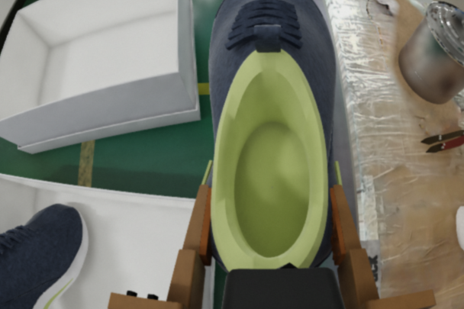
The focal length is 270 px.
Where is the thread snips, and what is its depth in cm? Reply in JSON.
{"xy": [433, 140], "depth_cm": 34.4}
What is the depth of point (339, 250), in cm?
10.3
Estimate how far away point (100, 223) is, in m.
0.323
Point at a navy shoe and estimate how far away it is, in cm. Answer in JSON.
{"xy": [290, 82], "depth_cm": 11.4}
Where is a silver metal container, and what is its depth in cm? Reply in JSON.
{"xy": [439, 40], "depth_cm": 27.4}
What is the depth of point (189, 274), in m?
0.090
